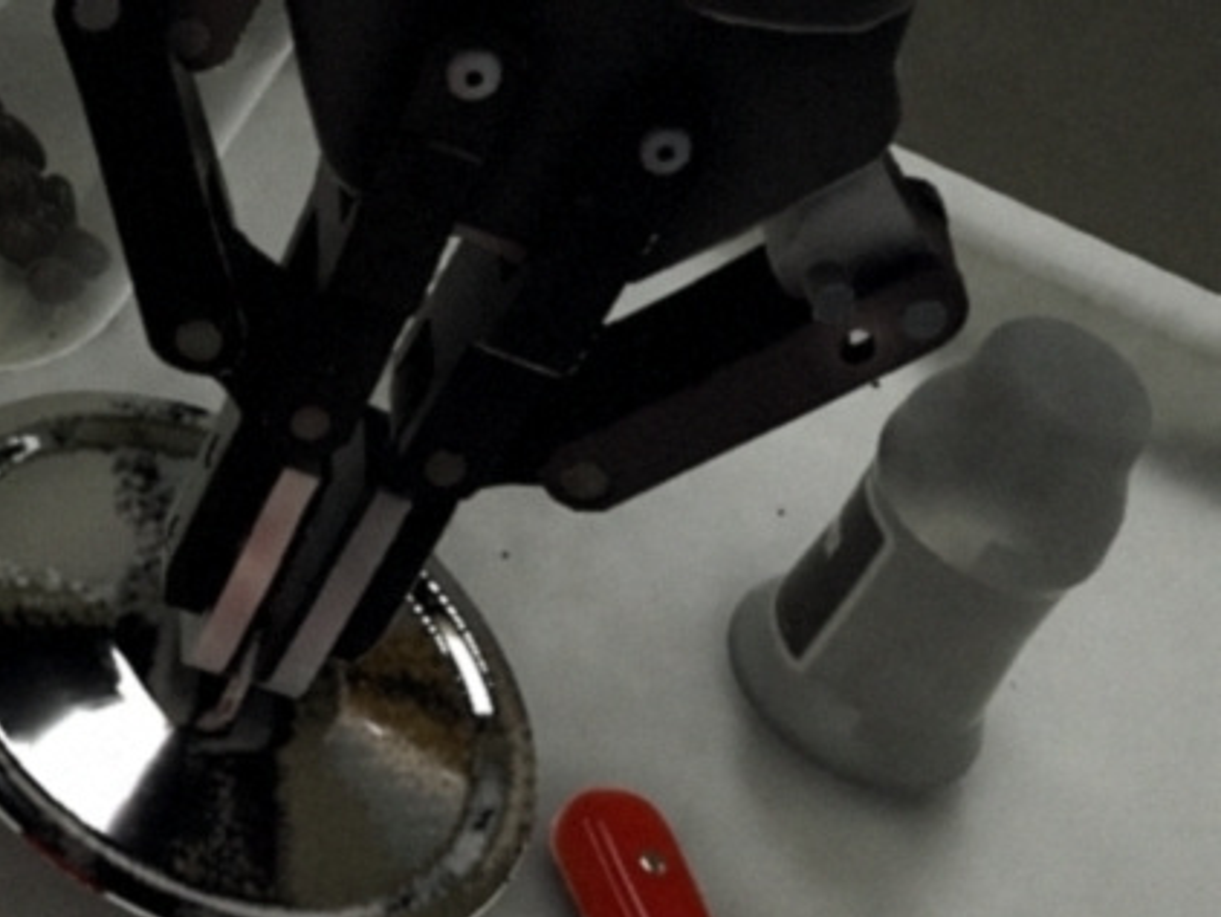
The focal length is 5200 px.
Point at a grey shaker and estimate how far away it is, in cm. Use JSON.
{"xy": [901, 594], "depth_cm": 77.2}
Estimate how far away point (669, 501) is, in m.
0.82
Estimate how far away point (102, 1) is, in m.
0.62
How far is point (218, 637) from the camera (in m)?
0.69
